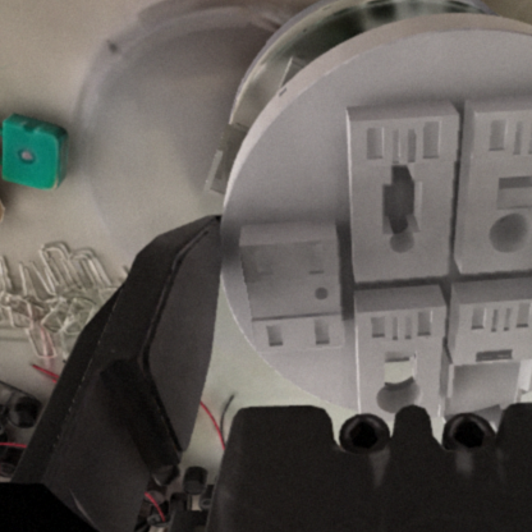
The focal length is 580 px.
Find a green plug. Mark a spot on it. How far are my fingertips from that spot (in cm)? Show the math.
Where the fingertips would meet: pixel (385, 217), depth ≈ 13.3 cm
Green plug: pixel (23, 160), depth ≈ 18.1 cm
Ahead = object depth − fingertip depth = 18.1 − 13.3 = 4.8 cm
Right of the fingertips ≈ -11.0 cm
Down from the fingertips ≈ -2.2 cm
Straight-line distance = √(ahead² + right² + down²) = √(4.8² + (-11.0)² + (-2.2)²) = 12.2 cm
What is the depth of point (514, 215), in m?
0.135
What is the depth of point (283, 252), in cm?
12.1
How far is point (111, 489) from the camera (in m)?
0.087
